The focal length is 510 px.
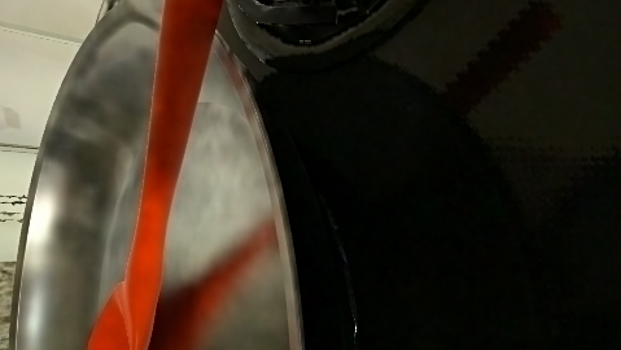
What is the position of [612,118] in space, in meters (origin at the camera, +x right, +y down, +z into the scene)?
(0.077, -0.015, 0.131)

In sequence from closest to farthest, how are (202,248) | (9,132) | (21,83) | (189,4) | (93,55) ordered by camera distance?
(189,4)
(202,248)
(93,55)
(9,132)
(21,83)

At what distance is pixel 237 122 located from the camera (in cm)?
23.6

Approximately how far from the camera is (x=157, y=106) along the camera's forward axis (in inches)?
6.82

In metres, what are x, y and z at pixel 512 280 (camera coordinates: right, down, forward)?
(0.058, 0.030, 0.150)

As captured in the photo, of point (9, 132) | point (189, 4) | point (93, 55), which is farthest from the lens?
point (9, 132)

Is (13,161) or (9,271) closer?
(9,271)

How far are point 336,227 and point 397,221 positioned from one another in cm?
3.1

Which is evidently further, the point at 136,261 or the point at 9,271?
the point at 9,271

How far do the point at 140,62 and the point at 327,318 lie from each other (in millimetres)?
197

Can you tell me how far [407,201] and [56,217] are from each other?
0.898 ft

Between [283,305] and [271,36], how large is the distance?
0.127 metres

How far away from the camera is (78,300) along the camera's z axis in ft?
1.178

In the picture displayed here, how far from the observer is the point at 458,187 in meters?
0.165

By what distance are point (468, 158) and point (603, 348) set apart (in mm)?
63

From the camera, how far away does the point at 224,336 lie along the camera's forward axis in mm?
227

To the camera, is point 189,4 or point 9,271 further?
point 9,271

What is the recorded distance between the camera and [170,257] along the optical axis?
0.275 m

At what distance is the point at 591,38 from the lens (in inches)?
5.35

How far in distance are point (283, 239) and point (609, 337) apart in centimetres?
8.5

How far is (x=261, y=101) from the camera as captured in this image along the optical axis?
16.5cm

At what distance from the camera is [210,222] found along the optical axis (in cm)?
24.6

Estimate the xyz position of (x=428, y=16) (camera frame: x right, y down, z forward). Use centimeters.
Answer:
(4.1, -5.6, 17.8)
